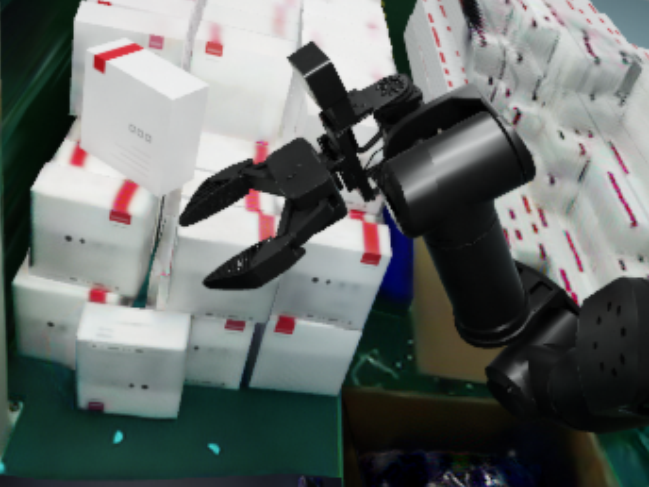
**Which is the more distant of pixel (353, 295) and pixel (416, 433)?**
pixel (416, 433)

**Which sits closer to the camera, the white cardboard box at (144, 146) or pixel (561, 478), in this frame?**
white cardboard box at (144, 146)

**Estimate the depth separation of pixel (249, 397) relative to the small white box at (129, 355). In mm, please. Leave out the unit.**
143

